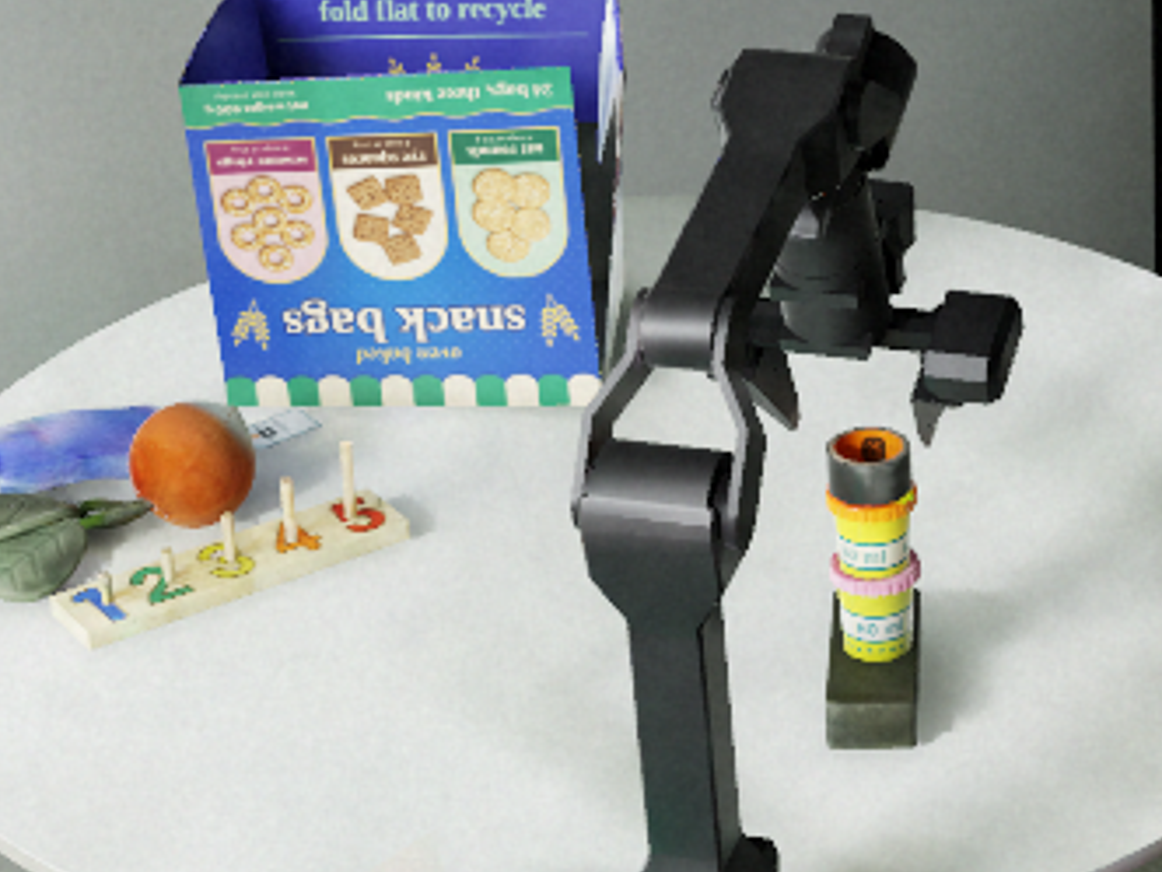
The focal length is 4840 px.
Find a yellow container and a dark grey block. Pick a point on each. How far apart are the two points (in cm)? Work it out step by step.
Yellow container: pixel (866, 548), depth ~ 266.0 cm
Dark grey block: pixel (855, 712), depth ~ 266.2 cm
Difference in the image plane ~ 9.1 cm
Depth difference = 266.2 - 266.0 = 0.2 cm
Straight-line distance = sqrt(difference in the image plane**2 + depth difference**2) = sqrt(9.1**2 + 0.2**2) = 9.1 cm
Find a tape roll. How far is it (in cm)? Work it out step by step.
Position in the image: (887, 474)
Edge pixels: (826, 467), (912, 467)
Size in pixels = 912 - 826 = 86 px
True size ~ 4.7 cm
Distance = focal length * true size / size in pixels = 4840 * 4.7 / 86 = 264.5 cm
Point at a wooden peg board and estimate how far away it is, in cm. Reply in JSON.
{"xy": [218, 569], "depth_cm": 285.3}
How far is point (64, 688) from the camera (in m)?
2.77
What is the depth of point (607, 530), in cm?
229.0
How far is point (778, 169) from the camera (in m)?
2.38
